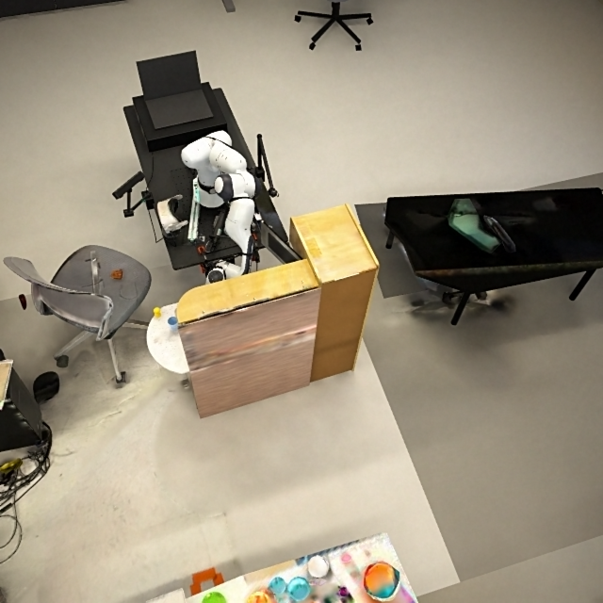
- distance from camera to the flat black box near (x=218, y=121)?
(A) 23.0 ft
(B) 12.3 ft
- B
- The chair near (x=116, y=299) to point (x=0, y=584), how far?
(A) 4.7 ft
(B) 2.4 ft
- A
- farther from camera: the laptop near (x=173, y=93) or point (x=0, y=584)?
(A) point (x=0, y=584)
(B) the laptop near (x=173, y=93)
- B
- i need the depth for point (x=497, y=341)
(A) 13.0 ft
(B) 26.9 ft
- A
- How far away from the viewer does the chair near (x=116, y=299) sit?
(A) 11.4 ft
(B) 5.8 ft
- A
- Which of point (x=288, y=298) and point (x=297, y=202) is at the front, depth-wise?
(A) point (x=297, y=202)
(B) point (x=288, y=298)
- B
- Find the distance between point (x=105, y=188) and the camera.
(A) 1.5 ft
(B) 3.1 ft
(C) 14.6 ft
(D) 6.8 ft
- C
